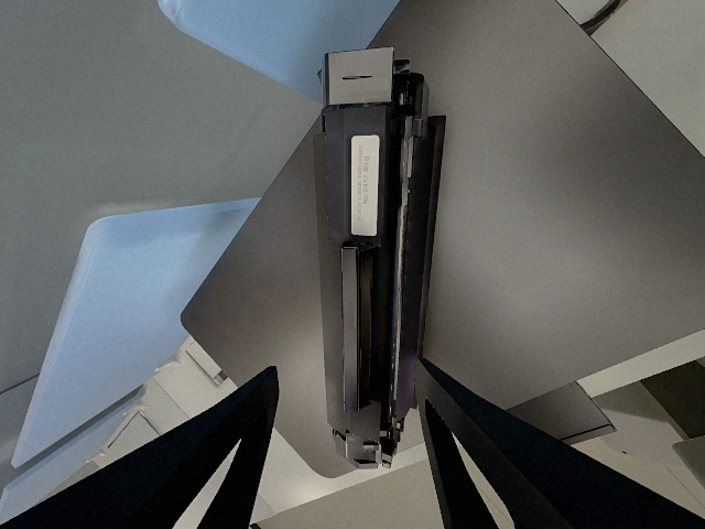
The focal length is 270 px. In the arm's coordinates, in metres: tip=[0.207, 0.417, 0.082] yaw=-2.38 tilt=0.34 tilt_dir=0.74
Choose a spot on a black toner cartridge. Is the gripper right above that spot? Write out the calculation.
Black toner cartridge: at (361, 203)
Spot straight below the gripper: (386, 301)
Error right in the picture ≈ -0.012 m
Error up in the picture ≈ 0.060 m
Picture right, in the arm's axes = (cos(yaw), sin(yaw)) = (cos(-2.38), sin(-2.38)) = (-0.724, -0.690)
Picture up, in the arm's axes = (-sin(yaw), cos(yaw)) = (0.690, -0.724)
Move = error right × picture right + error up × picture up = -0.012 × (-0.724, -0.690) + 0.060 × (0.690, -0.724) = (0.050, -0.035) m
New position = tip + move = (0.207, 0.417) + (0.050, -0.035) = (0.257, 0.382) m
Length of the move = √(0.050² + (-0.035)²) = 0.061 m
Lined up (within 0.02 m)? 0.061 ≥ 0.02, so no
